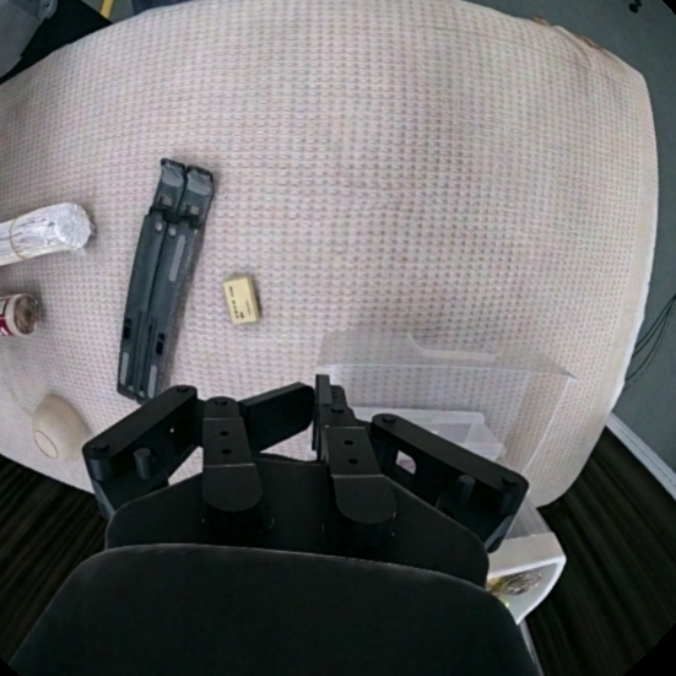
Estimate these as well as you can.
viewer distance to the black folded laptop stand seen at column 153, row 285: 27.7 centimetres
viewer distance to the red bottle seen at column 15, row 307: 24.6 centimetres
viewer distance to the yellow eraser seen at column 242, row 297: 28.5 centimetres
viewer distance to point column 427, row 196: 27.1 centimetres
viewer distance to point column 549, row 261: 29.7 centimetres
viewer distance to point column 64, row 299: 29.2 centimetres
